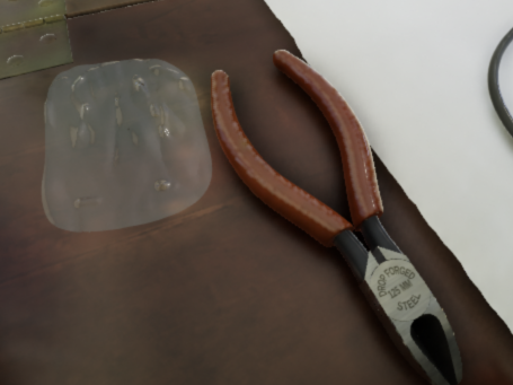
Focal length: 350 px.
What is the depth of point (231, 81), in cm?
14.6
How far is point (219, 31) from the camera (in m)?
0.161
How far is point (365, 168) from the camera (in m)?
0.114
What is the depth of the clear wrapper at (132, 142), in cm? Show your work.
Physical size ≈ 5.5 cm
Edges: (45, 153), (206, 134)
Apparent size = sqrt((206 - 45)^2 + (153 - 134)^2) = 162 px
Distance = focal length * physical size / apparent size = 350 * 5.5 / 162 = 11.9 cm
